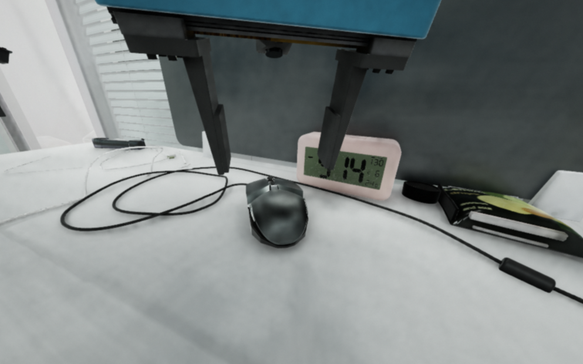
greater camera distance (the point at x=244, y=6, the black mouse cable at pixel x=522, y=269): the black mouse cable at pixel x=522, y=269
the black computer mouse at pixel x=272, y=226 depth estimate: 6.4 inches
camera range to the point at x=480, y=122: 8.7 inches
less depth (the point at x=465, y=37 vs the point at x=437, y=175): the point at x=465, y=37
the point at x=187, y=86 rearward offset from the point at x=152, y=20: 11.7 inches
